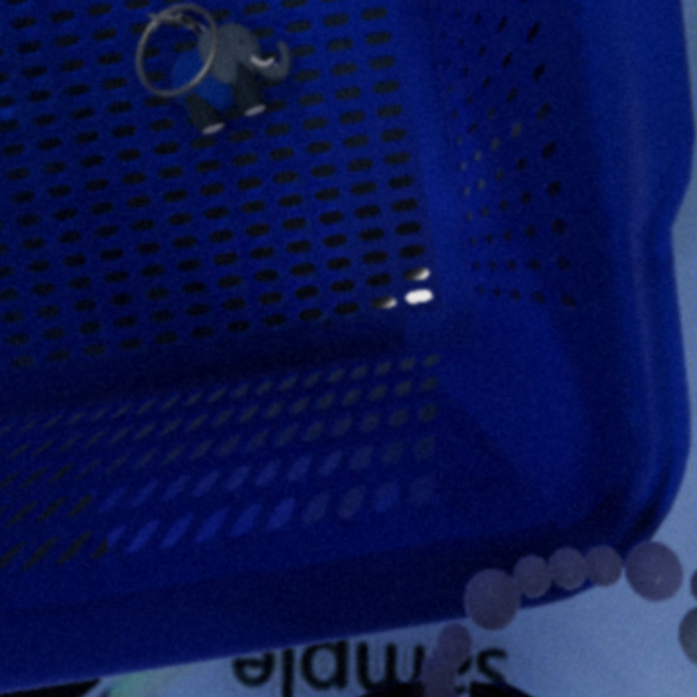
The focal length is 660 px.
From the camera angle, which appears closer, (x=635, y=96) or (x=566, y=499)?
(x=635, y=96)

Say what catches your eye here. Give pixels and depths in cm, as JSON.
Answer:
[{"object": "elephant charm keychain", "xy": [199, 82], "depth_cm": 19.9}]

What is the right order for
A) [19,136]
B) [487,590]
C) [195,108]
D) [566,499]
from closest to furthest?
[487,590], [566,499], [195,108], [19,136]

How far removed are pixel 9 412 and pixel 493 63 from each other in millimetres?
188

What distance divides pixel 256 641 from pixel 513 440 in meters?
0.063

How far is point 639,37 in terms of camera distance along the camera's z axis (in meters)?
0.094

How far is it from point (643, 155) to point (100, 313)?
184 millimetres

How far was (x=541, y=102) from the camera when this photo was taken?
0.118 m

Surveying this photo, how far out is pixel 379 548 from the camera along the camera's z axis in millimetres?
123

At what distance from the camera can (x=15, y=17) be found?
21.9 centimetres

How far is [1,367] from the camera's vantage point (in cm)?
24.0

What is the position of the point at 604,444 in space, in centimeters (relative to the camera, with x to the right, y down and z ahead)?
(4.7, 1.7, 11.5)

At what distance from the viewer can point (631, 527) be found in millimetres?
107

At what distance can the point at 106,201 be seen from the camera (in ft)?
0.739

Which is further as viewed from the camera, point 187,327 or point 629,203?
point 187,327

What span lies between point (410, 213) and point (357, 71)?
0.046 m

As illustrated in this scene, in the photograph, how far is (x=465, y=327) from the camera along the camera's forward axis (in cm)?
20.8

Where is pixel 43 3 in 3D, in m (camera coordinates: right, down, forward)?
(-0.091, -0.107, 0.216)
